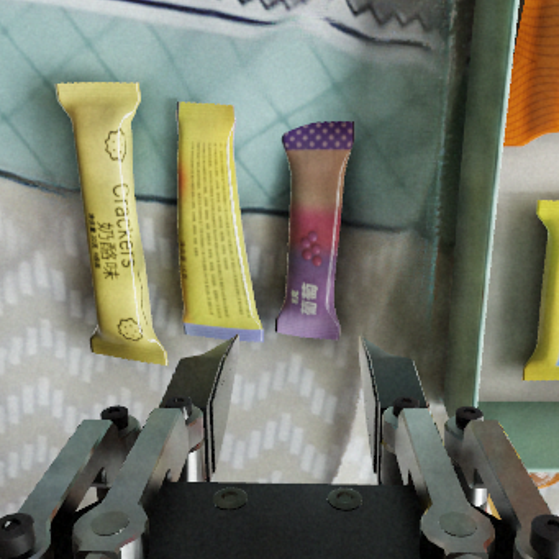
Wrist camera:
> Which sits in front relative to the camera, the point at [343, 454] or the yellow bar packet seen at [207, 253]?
Should be the yellow bar packet seen at [207, 253].
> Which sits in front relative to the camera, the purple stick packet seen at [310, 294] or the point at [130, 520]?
Should be the point at [130, 520].
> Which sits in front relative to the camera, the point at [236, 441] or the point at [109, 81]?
Should be the point at [109, 81].
